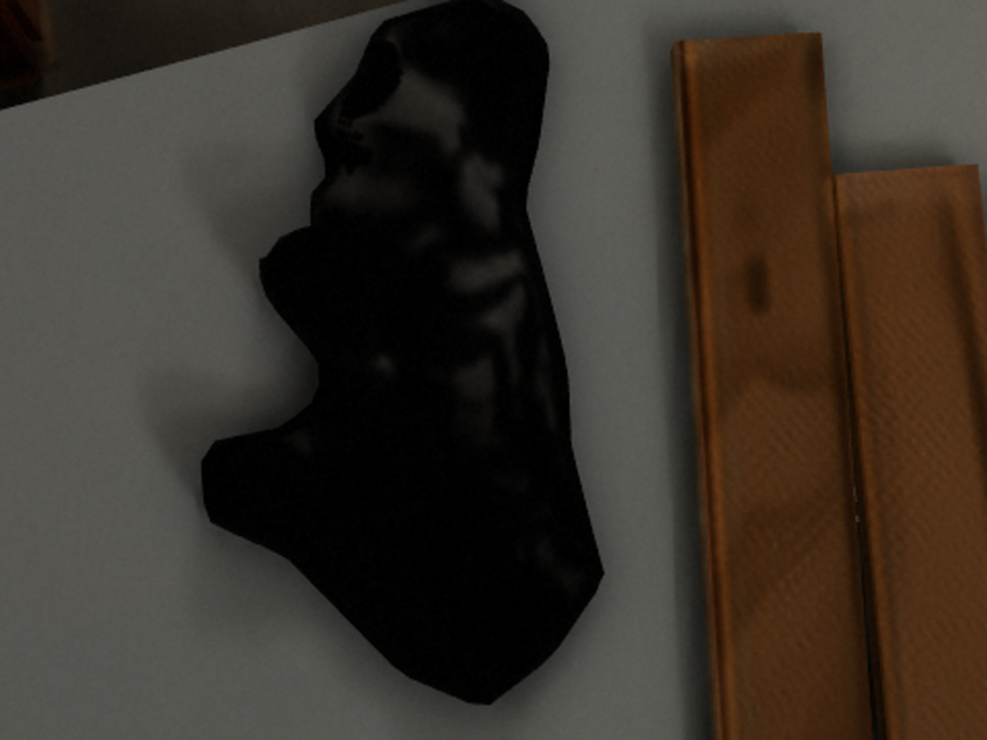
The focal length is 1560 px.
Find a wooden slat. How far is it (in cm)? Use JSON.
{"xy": [737, 109], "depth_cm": 43.3}
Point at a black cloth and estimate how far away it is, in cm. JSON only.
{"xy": [428, 405], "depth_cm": 41.9}
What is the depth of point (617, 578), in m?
0.431
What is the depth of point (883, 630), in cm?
41.2
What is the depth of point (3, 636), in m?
0.446
